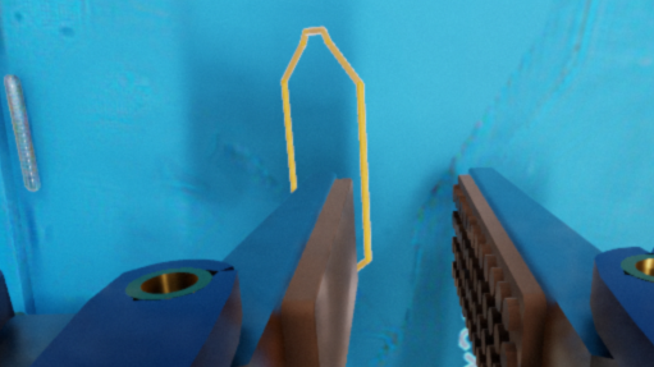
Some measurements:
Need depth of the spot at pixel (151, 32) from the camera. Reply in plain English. 11.7 cm or so.
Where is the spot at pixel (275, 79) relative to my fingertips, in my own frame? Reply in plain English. The fingertips need to go 2.7 cm left, 2.5 cm up and 3.0 cm forward.
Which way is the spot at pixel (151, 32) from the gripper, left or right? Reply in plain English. Confirmed: left.
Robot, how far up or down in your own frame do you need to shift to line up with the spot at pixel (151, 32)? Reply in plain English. Moving 3.4 cm up aligns it.
